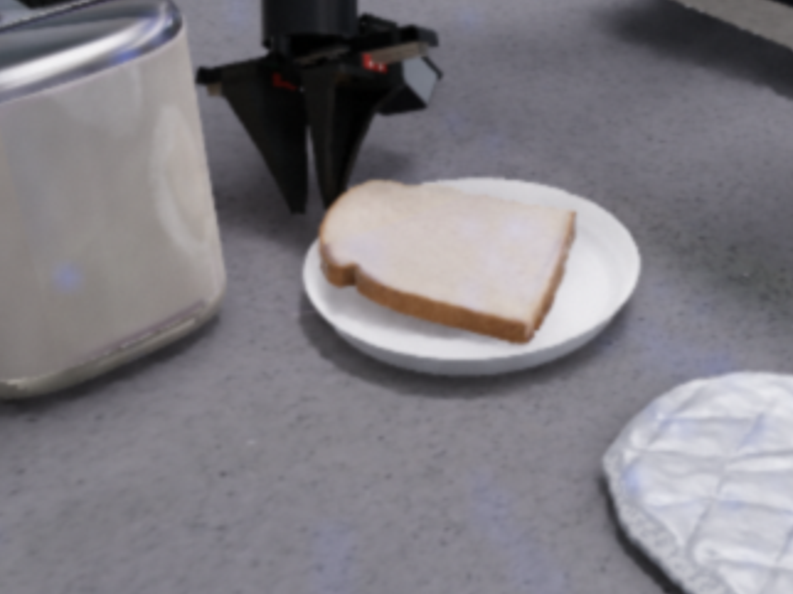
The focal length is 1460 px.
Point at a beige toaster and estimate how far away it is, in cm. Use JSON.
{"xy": [62, 114], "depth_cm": 68.4}
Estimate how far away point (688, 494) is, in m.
0.667
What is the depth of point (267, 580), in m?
0.660
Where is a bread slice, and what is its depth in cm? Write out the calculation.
Position in the image: (414, 257)
Opposite edges: (320, 234), (563, 280)
Size in the image = √((563 - 320)² + (280 - 234)²) = 247 px
Actual size ≈ 14.0 cm
Depth = focal length × actual size / size in the image = 1460 × 14.0 / 247 = 82.8 cm
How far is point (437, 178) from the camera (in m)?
0.941
